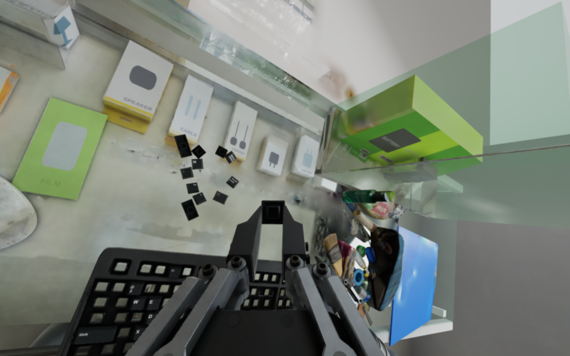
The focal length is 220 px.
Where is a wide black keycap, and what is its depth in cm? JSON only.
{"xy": [182, 149], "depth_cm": 36.6}
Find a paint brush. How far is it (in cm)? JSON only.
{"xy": [334, 258], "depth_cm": 52.1}
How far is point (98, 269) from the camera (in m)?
0.288
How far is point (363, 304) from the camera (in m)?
0.598
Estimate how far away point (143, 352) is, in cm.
6.8
